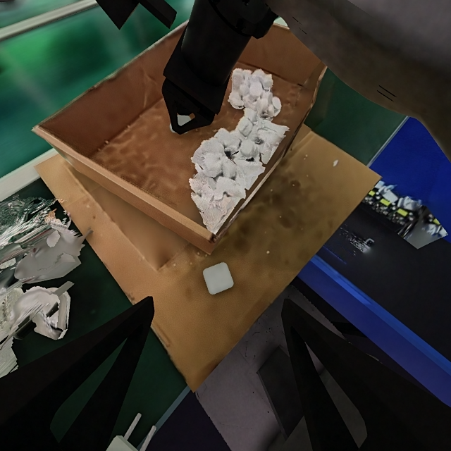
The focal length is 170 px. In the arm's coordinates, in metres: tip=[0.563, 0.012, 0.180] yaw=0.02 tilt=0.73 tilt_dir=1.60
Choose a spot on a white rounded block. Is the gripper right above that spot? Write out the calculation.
White rounded block: pixel (220, 275)
Going straight down, the gripper lands at: (220, 298)
Error right in the picture ≈ 0.000 m
Error up in the picture ≈ 0.026 m
Picture right, in the arm's axes = (cos(yaw), sin(yaw)) = (cos(0.02), sin(0.02)) = (1.000, 0.020)
Picture up, in the arm's axes = (-sin(yaw), cos(yaw)) = (-0.020, 1.000)
Move = error right × picture right + error up × picture up = 0.000 × (1.000, 0.020) + 0.026 × (-0.020, 1.000) = (-0.001, 0.026) m
Target = tip + move = (0.563, 0.012) + (-0.001, 0.026) = (0.562, 0.038) m
Length of the move = √((-0.001)² + 0.026²) = 0.026 m
Lined up (within 0.02 m)? 0.026 ≥ 0.02, so no
